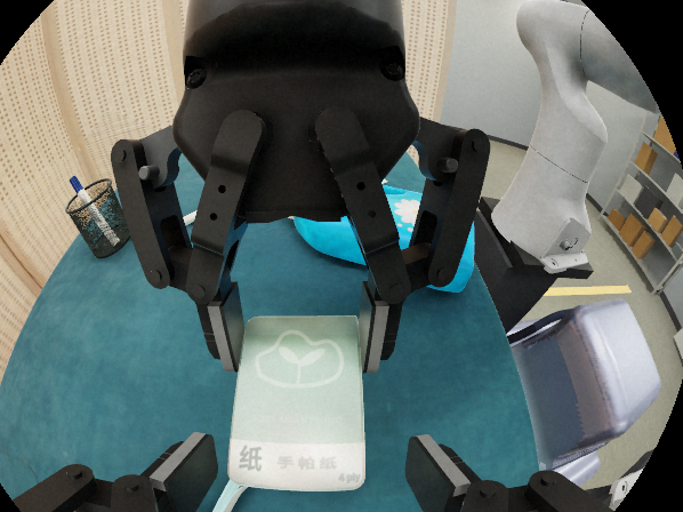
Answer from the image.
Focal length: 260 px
What lateral and vertical jog brings the TCP onto the line toward the black mesh pen holder near (99,254)? 358 millimetres left / 129 millimetres up
Quick one: lateral offset from the jaws to point (469,300)? 184 millimetres right
tcp to the black mesh pen holder near (99,254) along the approach axis, how far 231 millimetres
Which is nearer the gripper: point (38,373), or point (324,248)? Point (324,248)
